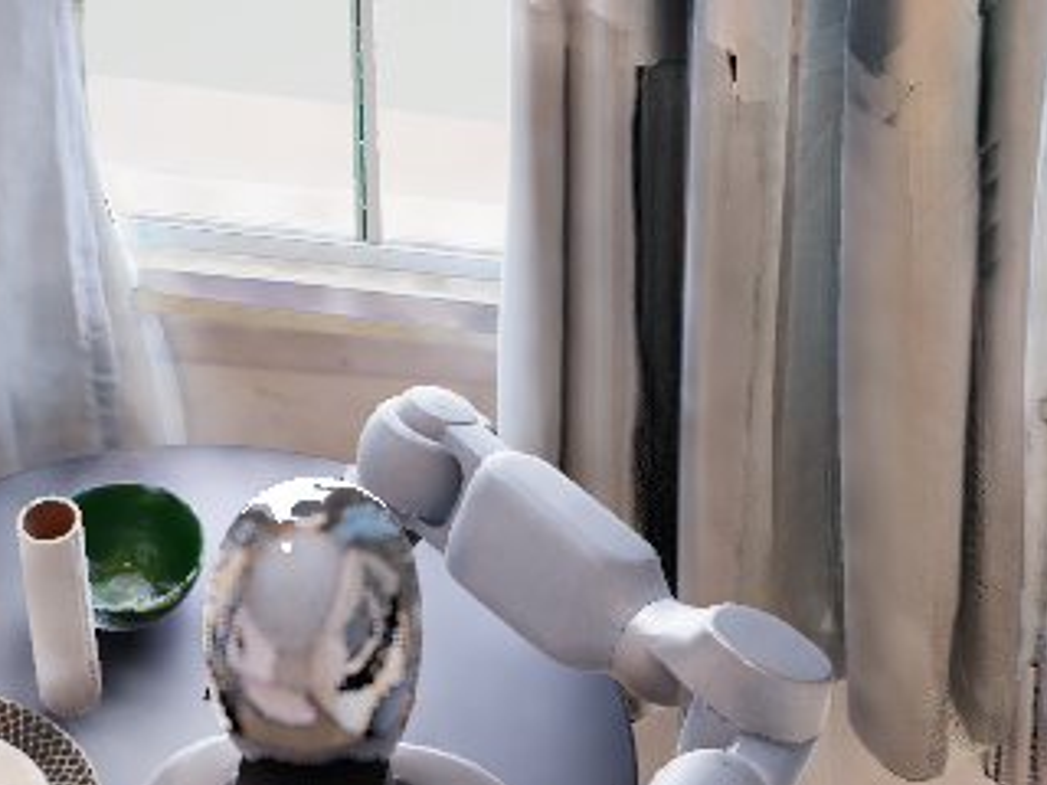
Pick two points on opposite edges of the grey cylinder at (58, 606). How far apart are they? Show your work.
Physical size ≈ 4.8 cm
Endpoints: (29, 610), (91, 602)
Size in pixels = √((91 - 29)² + (610 - 602)²) = 63 px
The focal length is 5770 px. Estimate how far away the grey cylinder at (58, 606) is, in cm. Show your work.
Distance = focal length × physical size / size in pixels = 5770 × 4.8 / 63 = 439.6 cm
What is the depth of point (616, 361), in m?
4.396
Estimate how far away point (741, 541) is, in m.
4.522
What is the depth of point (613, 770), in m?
4.432
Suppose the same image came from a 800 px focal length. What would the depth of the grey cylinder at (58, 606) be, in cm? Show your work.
Distance = focal length × physical size / size in pixels = 800 × 4.8 / 63 = 61.0 cm
